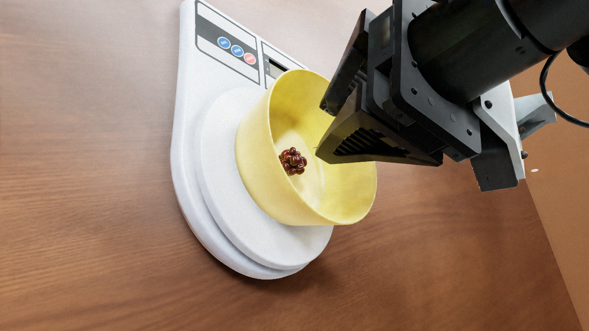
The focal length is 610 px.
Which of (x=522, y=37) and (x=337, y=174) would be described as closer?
(x=522, y=37)

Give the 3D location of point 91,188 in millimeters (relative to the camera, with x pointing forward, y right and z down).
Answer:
(384, -127, 15)

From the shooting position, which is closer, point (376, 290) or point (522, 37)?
point (522, 37)

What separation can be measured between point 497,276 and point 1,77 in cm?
62.9

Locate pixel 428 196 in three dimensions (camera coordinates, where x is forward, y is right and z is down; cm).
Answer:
(71.5, 15.6, 3.6)

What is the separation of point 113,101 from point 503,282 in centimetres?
56.9

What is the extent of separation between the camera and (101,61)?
1.393ft

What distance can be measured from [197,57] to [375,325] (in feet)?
0.931

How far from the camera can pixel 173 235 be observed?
41.9cm

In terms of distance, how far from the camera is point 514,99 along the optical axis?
39.7 cm

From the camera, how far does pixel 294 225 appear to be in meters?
0.458

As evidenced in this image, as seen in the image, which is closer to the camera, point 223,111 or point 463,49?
point 463,49

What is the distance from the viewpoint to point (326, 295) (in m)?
0.518

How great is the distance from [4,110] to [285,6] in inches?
13.29

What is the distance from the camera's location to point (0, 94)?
361 mm

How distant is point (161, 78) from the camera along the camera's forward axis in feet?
1.514

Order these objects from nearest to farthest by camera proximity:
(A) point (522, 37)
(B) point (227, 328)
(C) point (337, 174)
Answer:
(A) point (522, 37)
(B) point (227, 328)
(C) point (337, 174)

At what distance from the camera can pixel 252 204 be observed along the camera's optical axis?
1.418ft

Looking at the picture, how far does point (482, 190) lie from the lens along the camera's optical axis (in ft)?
1.297

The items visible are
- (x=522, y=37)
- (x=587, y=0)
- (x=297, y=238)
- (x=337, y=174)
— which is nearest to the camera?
(x=587, y=0)

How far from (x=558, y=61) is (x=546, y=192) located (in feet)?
0.669

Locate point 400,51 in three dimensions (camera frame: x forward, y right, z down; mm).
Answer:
(325, 56, -60)

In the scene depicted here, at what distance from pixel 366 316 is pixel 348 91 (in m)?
0.234
